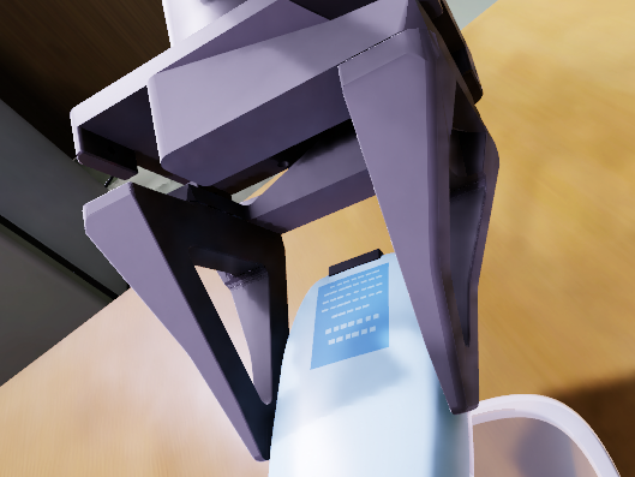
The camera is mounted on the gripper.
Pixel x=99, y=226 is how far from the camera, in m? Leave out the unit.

0.148

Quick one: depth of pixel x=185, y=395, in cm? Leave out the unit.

30.6

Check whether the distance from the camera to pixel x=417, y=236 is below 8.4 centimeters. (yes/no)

No

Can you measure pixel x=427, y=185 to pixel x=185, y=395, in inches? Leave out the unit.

9.2

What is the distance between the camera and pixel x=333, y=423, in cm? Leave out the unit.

13.2

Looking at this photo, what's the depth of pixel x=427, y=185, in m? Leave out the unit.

0.114

